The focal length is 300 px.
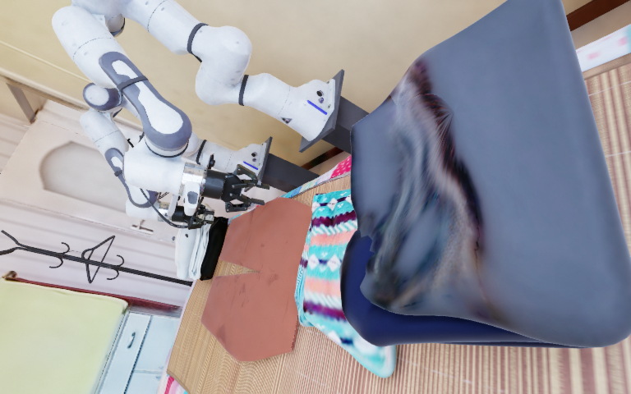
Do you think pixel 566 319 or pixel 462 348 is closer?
pixel 566 319

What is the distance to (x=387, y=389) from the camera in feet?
1.49

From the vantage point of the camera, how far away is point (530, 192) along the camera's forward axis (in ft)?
0.67

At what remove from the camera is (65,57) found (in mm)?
1628

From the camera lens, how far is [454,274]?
0.24m

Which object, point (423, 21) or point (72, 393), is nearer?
point (423, 21)

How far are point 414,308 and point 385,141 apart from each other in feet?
0.73

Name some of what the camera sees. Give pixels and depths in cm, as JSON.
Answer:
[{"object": "black metal coat stand", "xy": [60, 256], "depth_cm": 227.5}, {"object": "folded dark jumper", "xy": [373, 322], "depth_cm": 34.1}, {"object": "folded dark fabric", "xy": [533, 194], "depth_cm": 20.4}, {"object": "folded white sweatshirt", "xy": [185, 256], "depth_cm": 146.6}]

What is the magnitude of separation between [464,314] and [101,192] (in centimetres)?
313.7

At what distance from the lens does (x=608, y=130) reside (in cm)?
33.0

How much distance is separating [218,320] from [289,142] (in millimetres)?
1215

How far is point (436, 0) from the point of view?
38.55 inches

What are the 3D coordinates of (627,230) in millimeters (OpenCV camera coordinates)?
(297, 32, 289)

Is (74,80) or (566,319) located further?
(74,80)

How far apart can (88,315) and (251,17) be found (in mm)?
2315

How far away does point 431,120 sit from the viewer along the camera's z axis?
31.2 cm

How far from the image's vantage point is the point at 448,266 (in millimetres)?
251

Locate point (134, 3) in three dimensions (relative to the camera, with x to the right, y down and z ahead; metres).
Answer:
(-0.454, -0.485, 0.760)
